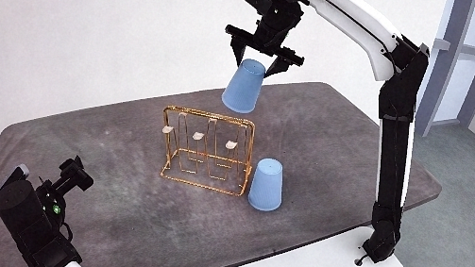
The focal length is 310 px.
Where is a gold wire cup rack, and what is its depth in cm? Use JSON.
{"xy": [201, 135], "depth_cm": 70.4}
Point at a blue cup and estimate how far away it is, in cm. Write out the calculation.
Position in the image: (261, 187)
Edges: (264, 211), (266, 158)
Size in pixels = sqrt((266 - 264)^2 + (211 - 158)^2) = 53 px
Physical size: about 12.7 cm
Depth = focal length * physical size / size in pixels = 310 * 12.7 / 53 = 74.3 cm
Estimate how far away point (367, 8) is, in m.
0.413
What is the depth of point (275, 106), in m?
1.148
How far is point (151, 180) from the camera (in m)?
0.773
